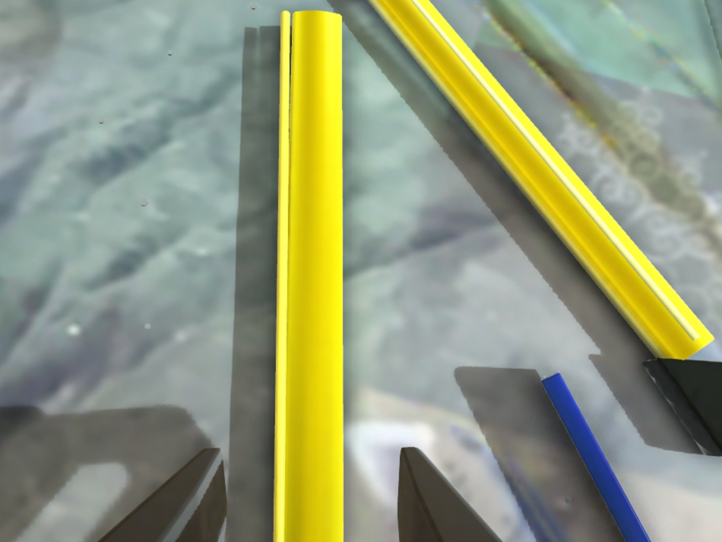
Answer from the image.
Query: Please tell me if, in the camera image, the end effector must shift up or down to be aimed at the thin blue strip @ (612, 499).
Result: down
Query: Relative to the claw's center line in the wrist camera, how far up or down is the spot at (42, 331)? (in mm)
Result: 2 up
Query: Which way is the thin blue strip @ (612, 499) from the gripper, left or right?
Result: right
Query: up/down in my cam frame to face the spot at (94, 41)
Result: up
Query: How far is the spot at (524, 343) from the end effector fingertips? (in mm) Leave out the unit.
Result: 64
